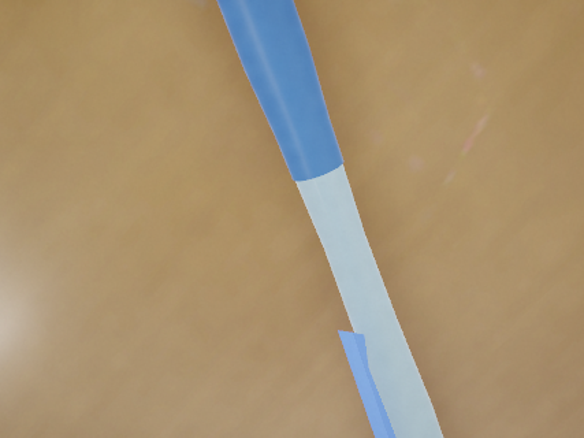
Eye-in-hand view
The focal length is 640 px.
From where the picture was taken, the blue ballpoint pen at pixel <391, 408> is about 120 millimetres away.
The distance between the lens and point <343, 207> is 109 millimetres.
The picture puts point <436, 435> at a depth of 123 millimetres.
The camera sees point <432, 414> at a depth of 123 millimetres.
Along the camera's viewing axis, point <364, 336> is 117 millimetres out.
